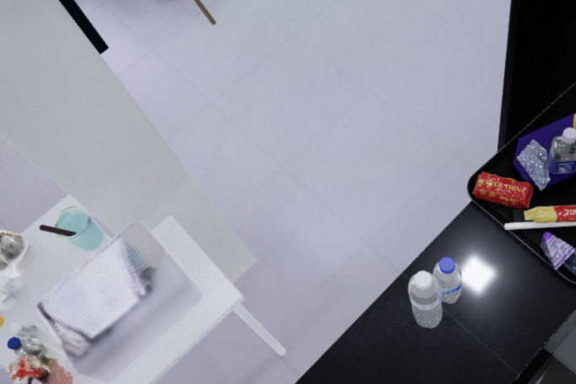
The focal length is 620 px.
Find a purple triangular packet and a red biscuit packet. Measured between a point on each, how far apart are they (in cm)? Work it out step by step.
Purple triangular packet: at (559, 250), depth ≈ 131.0 cm
Red biscuit packet: at (518, 198), depth ≈ 137.3 cm
Difference across the image ≈ 12.7 cm
Depth difference = 137.3 − 131.0 = 6.3 cm
Distance = √(difference across the image² + depth difference²) = √(12.7² + 6.3²) = 14.2 cm
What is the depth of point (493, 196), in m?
1.393
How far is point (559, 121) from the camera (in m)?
1.463
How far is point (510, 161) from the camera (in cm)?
147.3
